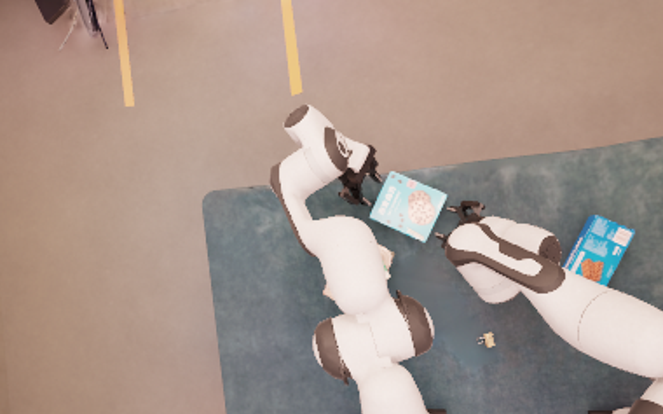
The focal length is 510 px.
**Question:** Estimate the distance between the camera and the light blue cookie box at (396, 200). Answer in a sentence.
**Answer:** I'd say 1.34 m.

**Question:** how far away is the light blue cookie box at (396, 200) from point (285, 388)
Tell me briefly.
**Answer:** Approximately 0.60 m.

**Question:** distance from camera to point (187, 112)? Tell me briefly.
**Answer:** Estimated at 2.27 m.

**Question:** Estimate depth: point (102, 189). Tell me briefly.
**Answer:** Estimated at 2.30 m.

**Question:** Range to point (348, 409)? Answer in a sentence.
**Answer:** It's about 1.36 m away.

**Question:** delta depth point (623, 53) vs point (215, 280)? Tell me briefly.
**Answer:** About 0.60 m further away.

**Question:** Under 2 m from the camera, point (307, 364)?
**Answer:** Yes

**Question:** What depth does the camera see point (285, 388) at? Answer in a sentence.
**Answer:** The depth is 1.39 m.

